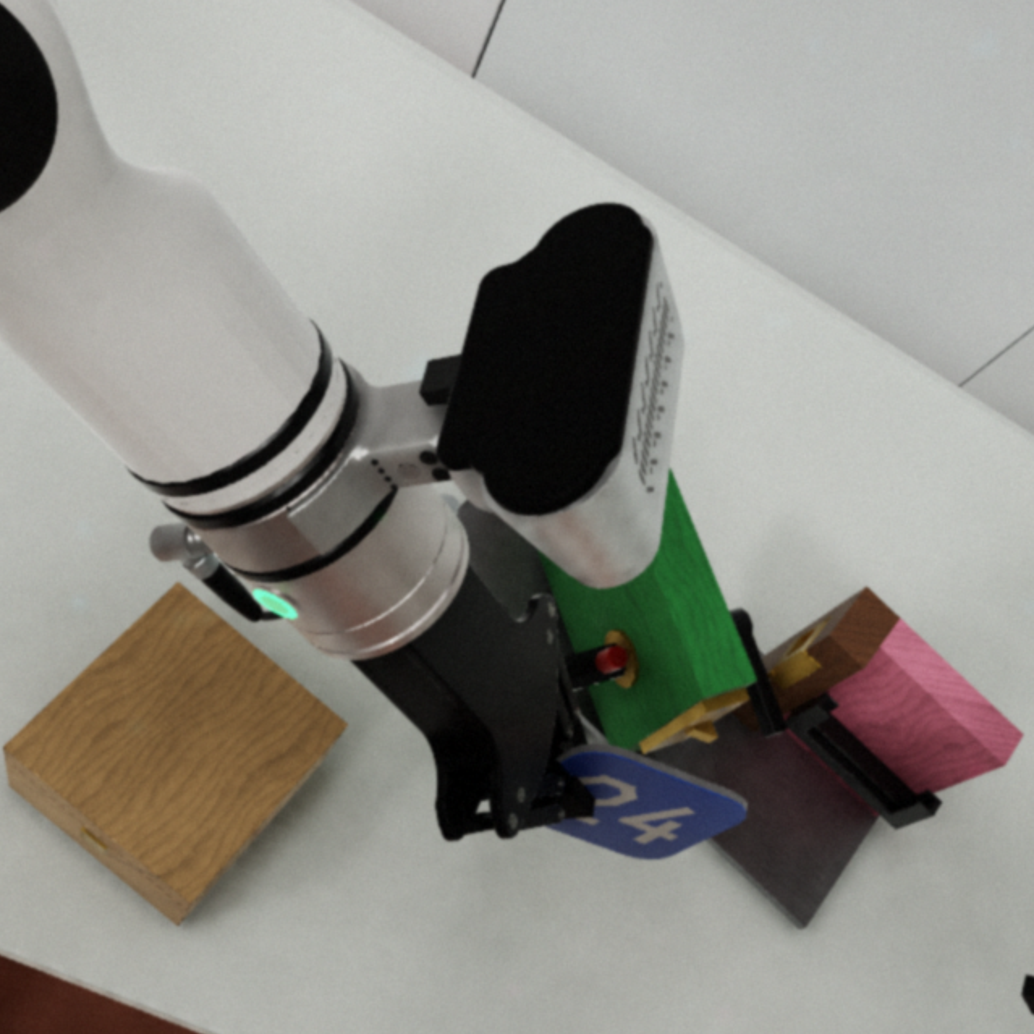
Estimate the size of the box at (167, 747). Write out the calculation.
Physical size ≈ 11.2 cm
Edge pixels: (82, 847), (255, 646)
Apparent size = √((255 - 82)² + (847 - 646)²) = 265 px
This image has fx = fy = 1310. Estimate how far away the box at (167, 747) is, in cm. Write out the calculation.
Distance = focal length · physical size / apparent size = 1310 · 11.2 / 265 = 55.4 cm
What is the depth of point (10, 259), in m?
0.251
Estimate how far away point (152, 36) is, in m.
0.788
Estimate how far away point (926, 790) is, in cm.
66.7
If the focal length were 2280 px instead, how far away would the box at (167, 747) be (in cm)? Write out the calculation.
Distance = focal length · physical size / apparent size = 2280 · 11.2 / 265 = 96.4 cm
